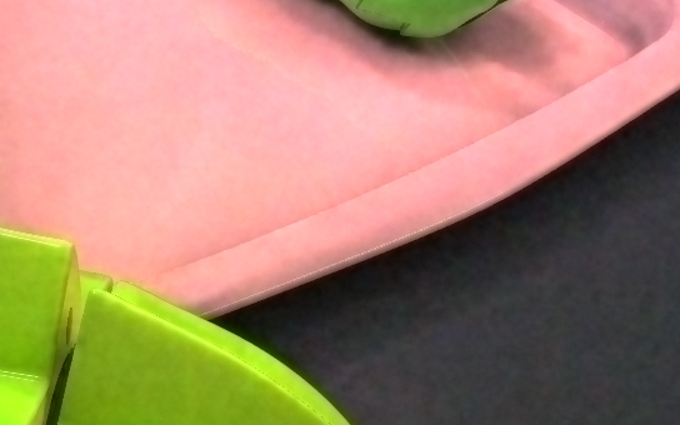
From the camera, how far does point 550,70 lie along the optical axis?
34.0cm

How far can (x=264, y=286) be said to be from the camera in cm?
27.2

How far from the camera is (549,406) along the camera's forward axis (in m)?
0.272

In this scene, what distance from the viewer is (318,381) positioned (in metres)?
0.275

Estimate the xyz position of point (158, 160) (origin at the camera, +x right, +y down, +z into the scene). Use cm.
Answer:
(-3.1, -0.9, 31.3)

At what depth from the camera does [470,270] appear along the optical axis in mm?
297

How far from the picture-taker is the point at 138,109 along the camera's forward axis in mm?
325

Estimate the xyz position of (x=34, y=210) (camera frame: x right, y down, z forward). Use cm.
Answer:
(-5.1, 0.0, 30.2)

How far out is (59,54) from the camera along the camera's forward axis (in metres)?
0.338

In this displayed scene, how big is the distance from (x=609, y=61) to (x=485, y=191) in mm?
63

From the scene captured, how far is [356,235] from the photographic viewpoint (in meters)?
0.282

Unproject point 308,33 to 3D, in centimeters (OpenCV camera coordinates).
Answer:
(-0.6, -3.4, 34.6)

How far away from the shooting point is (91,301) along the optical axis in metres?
0.214
